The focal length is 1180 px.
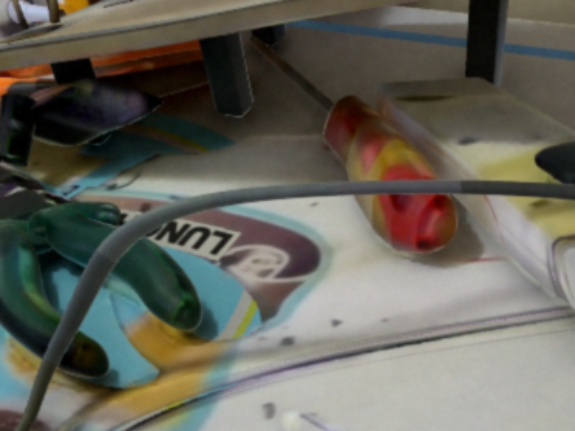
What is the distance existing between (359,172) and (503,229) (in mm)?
71

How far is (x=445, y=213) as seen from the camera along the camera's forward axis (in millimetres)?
430

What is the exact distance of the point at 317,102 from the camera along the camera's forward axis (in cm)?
53.7

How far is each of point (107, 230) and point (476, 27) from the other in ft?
0.615

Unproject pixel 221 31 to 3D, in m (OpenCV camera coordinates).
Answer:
(-0.025, -0.069, 0.445)

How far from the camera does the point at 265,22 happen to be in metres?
0.436

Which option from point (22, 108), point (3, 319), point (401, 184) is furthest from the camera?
point (22, 108)

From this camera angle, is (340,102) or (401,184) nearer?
(401,184)

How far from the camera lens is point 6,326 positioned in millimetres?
415

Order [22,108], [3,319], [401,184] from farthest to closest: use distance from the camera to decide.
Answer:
[22,108], [3,319], [401,184]

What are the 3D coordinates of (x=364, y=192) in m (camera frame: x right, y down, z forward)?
(0.025, -0.007, 0.380)

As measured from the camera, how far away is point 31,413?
1.254 ft

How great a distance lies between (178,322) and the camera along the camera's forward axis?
1.361 feet

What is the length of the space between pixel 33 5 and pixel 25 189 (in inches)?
6.25

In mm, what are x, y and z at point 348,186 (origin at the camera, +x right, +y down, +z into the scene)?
(20, -9, 380)

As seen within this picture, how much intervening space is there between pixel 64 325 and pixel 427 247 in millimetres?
137

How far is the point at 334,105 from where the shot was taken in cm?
51.3

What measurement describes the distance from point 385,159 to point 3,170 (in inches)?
6.73

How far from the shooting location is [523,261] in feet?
1.389

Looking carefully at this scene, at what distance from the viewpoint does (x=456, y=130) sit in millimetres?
462

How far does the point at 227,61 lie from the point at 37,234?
12.4 centimetres
